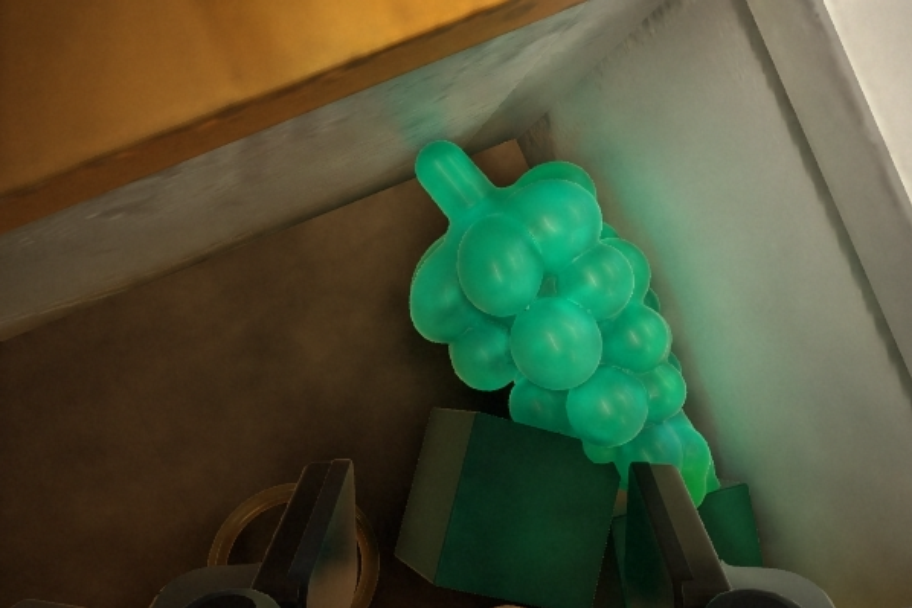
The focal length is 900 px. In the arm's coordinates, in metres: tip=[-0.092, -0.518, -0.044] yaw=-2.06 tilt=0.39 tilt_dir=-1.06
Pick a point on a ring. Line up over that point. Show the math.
Ring: at (281, 492)
Where the gripper would land: (481, 515)
Offset right in the picture ≈ -0.033 m
Offset up in the picture ≈ 0.002 m
Picture right, in the arm's axes = (cos(yaw), sin(yaw)) = (cos(-2.06), sin(-2.06)) = (-0.470, -0.883)
Picture up, in the arm's axes = (-sin(yaw), cos(yaw)) = (0.883, -0.470)
Move = offset right · picture right + offset up · picture up = -0.033 · (-0.470, -0.883) + 0.002 · (0.883, -0.470) = (0.017, 0.028) m
Goal = tip + move = (-0.092, -0.518) + (0.017, 0.028) = (-0.075, -0.490) m
Distance to move = √(0.017² + 0.028²) = 0.033 m
Lined up before the move (within 0.02 m)? 0.033 ≥ 0.02, so no
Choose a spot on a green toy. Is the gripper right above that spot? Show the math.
Green toy: at (525, 300)
Where the gripper would land: (481, 515)
Offset right in the picture ≈ 0.005 m
Offset up in the picture ≈ 0.035 m
Picture right, in the arm's axes = (cos(yaw), sin(yaw)) = (cos(-2.06), sin(-2.06)) = (-0.470, -0.883)
Picture up, in the arm's axes = (-sin(yaw), cos(yaw)) = (0.883, -0.470)
Move = offset right · picture right + offset up · picture up = 0.005 · (-0.470, -0.883) + 0.035 · (0.883, -0.470) = (0.029, -0.021) m
Goal = tip + move = (-0.092, -0.518) + (0.029, -0.021) = (-0.063, -0.539) m
Distance to move = √(0.029² + (-0.021)²) = 0.036 m
Lined up (within 0.02 m)? 0.036 ≥ 0.02, so no
